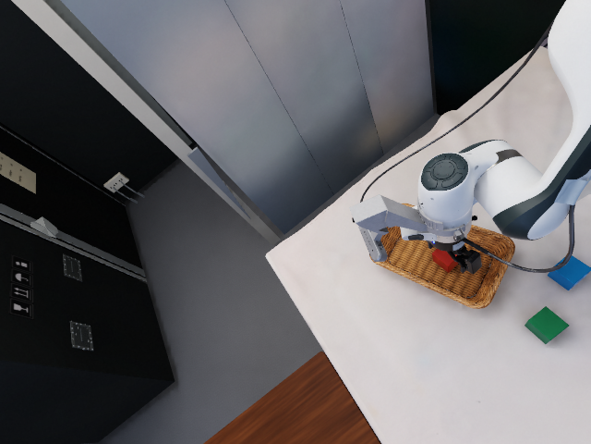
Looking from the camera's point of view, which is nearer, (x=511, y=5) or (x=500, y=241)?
(x=500, y=241)

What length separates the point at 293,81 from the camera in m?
1.399

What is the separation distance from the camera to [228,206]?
7.755ft

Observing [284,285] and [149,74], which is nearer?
[284,285]

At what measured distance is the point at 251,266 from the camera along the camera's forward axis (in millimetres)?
2034

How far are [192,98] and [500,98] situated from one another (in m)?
1.050

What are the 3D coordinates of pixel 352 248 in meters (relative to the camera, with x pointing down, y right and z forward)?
(0.079, 0.170, 0.987)

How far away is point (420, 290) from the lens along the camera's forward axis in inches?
33.59

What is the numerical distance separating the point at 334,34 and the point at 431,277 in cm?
105.8

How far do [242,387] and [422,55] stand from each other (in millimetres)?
1922

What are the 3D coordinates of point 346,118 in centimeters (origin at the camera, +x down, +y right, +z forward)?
(-52.7, 26.2, 168.5)

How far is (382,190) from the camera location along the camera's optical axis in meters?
1.041

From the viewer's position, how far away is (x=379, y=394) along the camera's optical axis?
2.558 ft

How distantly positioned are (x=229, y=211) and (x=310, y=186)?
732 mm

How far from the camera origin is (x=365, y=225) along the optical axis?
56.9 centimetres

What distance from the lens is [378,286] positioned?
0.903 metres

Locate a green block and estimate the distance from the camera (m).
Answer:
[549,324], 0.675 m

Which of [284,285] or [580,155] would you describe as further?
[284,285]
